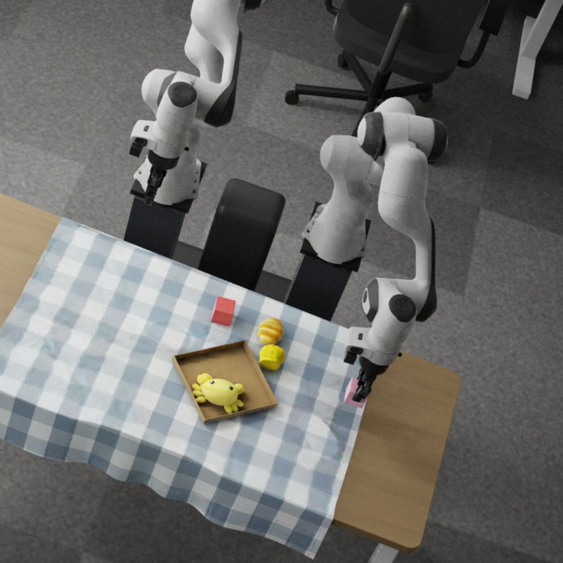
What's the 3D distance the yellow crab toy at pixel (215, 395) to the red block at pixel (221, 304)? 1.0 feet
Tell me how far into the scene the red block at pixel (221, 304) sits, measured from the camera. 11.8 feet
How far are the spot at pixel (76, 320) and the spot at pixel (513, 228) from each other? 7.5 feet
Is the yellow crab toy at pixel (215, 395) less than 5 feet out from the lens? no
